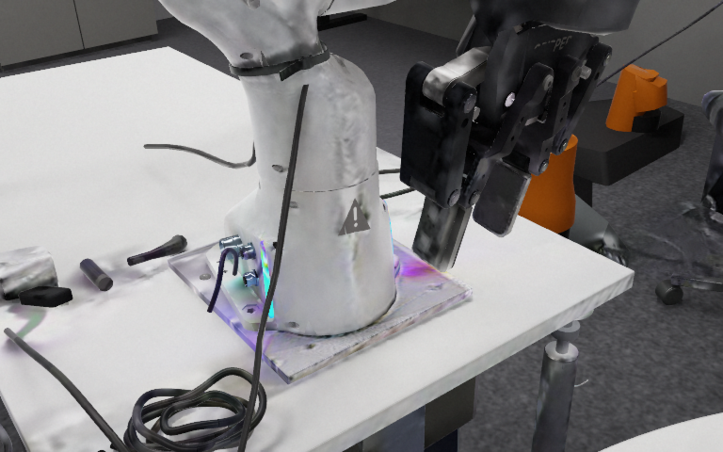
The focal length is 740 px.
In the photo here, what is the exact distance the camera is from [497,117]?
12.26 inches

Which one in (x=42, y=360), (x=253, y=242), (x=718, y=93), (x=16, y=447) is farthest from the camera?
(x=718, y=93)

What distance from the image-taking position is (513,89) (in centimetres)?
30.6

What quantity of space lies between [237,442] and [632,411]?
129.8 centimetres

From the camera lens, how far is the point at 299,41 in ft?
1.840

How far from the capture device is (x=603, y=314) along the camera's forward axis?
6.404 feet

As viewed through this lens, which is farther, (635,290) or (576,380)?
(635,290)

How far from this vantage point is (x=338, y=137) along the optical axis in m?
0.616

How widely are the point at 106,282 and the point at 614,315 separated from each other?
1511mm

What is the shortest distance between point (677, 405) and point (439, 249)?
152.8 centimetres

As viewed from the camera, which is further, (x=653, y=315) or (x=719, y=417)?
(x=653, y=315)

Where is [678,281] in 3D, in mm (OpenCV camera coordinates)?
(831, 144, 1945)

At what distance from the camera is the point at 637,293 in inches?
80.02

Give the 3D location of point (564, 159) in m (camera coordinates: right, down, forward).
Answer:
(0.518, -0.169, 1.892)

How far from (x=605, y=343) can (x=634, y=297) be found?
0.774ft

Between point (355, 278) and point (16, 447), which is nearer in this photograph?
point (355, 278)

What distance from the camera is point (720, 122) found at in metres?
1.706

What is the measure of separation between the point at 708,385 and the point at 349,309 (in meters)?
1.334

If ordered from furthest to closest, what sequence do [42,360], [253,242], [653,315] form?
1. [653,315]
2. [253,242]
3. [42,360]

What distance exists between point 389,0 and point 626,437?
50.14 inches

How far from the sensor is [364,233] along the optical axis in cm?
67.4

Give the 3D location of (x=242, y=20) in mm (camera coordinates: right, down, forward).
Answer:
(-87, -150, 541)

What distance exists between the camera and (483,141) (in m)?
0.320
